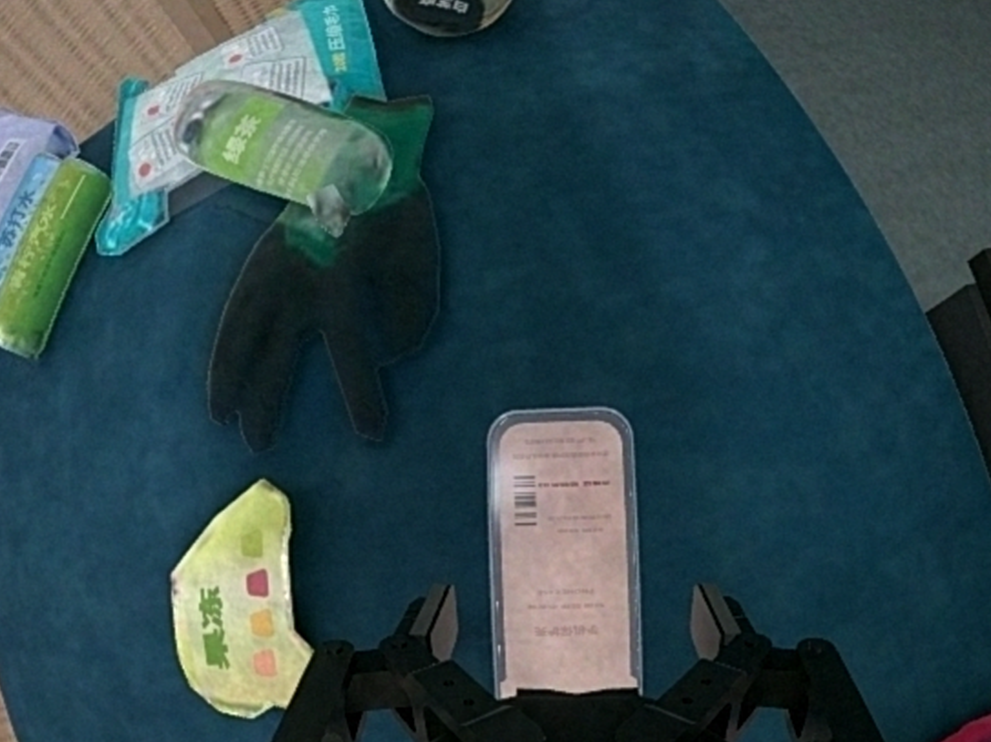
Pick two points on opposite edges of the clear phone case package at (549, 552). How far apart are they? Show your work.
Physical size ≈ 6.8 cm
Opposite edges: (489, 555), (638, 549)
Size in the image = √((638 − 489)² + (555 − 549)²) = 149 px
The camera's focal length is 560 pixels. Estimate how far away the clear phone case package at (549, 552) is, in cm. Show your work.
Distance from the camera = focal length × physical size / size in the image = 560 × 6.8 / 149 = 25.6 cm
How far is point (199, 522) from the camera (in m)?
0.26
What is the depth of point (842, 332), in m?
0.28
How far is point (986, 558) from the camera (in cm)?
25.0
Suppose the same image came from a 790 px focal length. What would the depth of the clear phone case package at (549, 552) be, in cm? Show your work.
Distance from the camera = focal length × physical size / size in the image = 790 × 6.8 / 149 = 36.1 cm
